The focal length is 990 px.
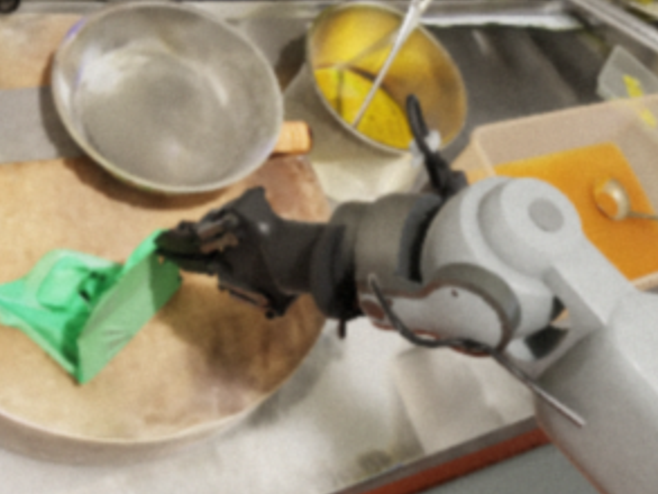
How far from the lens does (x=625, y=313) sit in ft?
1.74

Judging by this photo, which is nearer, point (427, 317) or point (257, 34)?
point (427, 317)

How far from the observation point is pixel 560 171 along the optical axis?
1.30 m

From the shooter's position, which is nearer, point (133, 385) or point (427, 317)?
point (427, 317)

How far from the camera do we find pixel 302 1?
1210 millimetres

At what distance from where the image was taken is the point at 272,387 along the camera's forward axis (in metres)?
0.89

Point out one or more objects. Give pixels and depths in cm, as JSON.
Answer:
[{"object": "metal bowl", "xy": [192, 99], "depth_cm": 96.0}, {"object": "green cloth", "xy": [57, 313], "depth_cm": 82.6}, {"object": "steel ladle", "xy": [403, 34], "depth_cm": 113.9}]

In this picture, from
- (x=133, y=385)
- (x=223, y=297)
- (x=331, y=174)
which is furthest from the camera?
(x=331, y=174)

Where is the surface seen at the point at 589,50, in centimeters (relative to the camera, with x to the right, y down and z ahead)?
(38.7, -29.1, 146.6)

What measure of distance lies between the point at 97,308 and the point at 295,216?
300mm

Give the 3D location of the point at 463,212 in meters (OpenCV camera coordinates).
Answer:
(0.076, -0.019, 0.557)

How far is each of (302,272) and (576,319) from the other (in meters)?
0.19

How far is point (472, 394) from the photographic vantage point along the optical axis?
1084 millimetres

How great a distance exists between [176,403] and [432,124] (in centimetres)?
49.7

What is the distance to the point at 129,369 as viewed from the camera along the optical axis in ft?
2.75

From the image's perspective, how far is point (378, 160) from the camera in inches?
42.19

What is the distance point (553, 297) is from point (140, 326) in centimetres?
40.8

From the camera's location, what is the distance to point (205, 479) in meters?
0.91
